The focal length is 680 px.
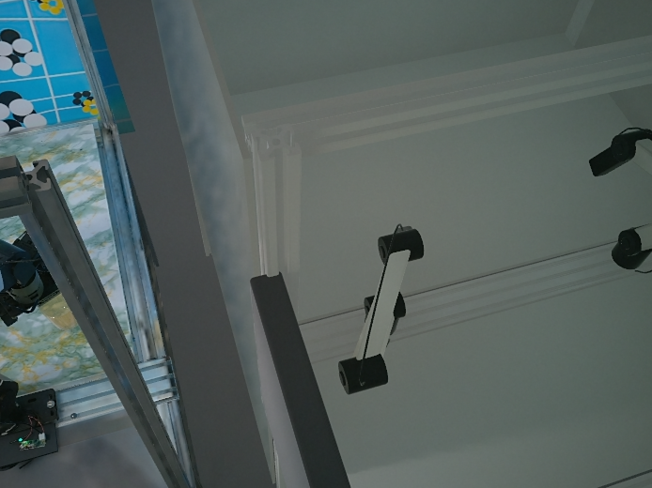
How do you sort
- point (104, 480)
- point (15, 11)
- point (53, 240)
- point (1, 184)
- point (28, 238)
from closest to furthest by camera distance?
point (1, 184) < point (53, 240) < point (28, 238) < point (104, 480) < point (15, 11)

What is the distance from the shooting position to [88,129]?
5.715ft

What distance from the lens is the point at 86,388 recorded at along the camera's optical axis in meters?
1.365

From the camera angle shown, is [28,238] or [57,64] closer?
[28,238]

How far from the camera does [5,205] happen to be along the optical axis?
0.467 meters

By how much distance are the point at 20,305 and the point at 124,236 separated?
1.326 feet

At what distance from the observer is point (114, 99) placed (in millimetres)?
1766

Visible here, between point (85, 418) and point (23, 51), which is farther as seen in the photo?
point (23, 51)

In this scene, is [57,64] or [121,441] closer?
[121,441]

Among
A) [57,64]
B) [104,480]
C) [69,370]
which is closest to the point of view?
[104,480]

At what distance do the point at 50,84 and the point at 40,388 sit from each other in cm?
76.3

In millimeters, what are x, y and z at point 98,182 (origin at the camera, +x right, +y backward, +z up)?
(-556, -1650, 150)

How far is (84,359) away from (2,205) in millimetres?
1009

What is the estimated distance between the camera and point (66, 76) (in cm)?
167.0

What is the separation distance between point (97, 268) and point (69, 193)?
0.763 feet

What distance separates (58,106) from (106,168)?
0.199 metres

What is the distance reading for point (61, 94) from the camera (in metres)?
1.708

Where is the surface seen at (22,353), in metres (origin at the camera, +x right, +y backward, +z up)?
(-0.631, -1.401, -0.227)

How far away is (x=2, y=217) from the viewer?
46.8 centimetres

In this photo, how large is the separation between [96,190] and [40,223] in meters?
1.168

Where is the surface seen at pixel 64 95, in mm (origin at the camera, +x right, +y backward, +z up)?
(-662, -1713, 376)

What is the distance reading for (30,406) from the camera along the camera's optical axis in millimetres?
1324

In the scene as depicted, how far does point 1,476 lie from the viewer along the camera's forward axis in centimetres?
126.4
